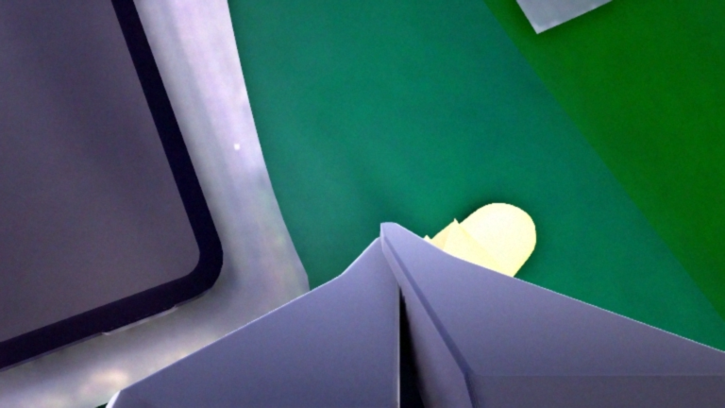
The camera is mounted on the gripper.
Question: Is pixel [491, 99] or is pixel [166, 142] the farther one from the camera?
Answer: pixel [491, 99]

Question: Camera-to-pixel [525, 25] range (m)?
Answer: 0.293 meters

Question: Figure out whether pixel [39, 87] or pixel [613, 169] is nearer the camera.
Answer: pixel [39, 87]

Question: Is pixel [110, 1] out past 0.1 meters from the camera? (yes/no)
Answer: yes

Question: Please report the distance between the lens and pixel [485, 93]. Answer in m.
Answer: 0.280 meters

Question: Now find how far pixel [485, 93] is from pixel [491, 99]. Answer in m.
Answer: 0.004 meters

